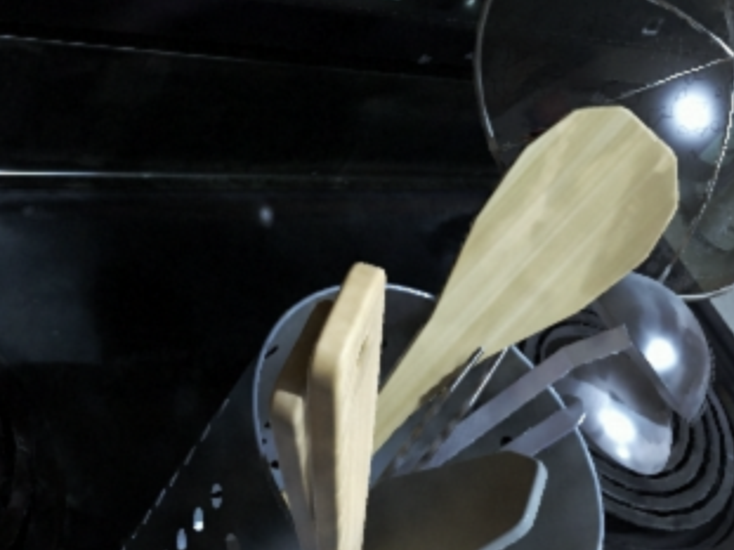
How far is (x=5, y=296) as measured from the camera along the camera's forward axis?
0.466 metres

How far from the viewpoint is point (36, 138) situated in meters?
0.493

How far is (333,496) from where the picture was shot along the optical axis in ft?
0.646

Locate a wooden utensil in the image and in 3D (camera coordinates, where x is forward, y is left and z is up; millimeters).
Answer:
(520, 270), at (323, -52, 2)

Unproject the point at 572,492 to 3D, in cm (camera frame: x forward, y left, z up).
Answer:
(31.7, -6.7, -7.1)

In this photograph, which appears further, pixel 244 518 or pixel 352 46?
pixel 352 46

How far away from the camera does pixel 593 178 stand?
12.42 inches

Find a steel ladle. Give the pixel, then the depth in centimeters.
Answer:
(685, 357), 31.9 centimeters

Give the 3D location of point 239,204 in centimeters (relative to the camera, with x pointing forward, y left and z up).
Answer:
(57.4, 7.8, 4.3)

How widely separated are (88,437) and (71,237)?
12.2 centimetres

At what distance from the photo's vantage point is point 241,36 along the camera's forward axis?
47.7 cm

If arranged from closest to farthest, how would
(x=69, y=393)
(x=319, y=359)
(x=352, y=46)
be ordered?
(x=319, y=359)
(x=69, y=393)
(x=352, y=46)

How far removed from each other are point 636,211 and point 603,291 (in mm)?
29

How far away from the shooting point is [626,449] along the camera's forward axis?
32.7 cm

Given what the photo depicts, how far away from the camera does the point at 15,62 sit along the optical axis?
0.450 m

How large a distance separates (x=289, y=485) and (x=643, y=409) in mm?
177

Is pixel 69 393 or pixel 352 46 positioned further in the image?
pixel 352 46

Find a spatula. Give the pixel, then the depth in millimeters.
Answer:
(473, 492), 264 millimeters

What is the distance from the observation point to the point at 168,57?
48.9 cm

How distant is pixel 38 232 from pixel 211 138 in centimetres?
11.3
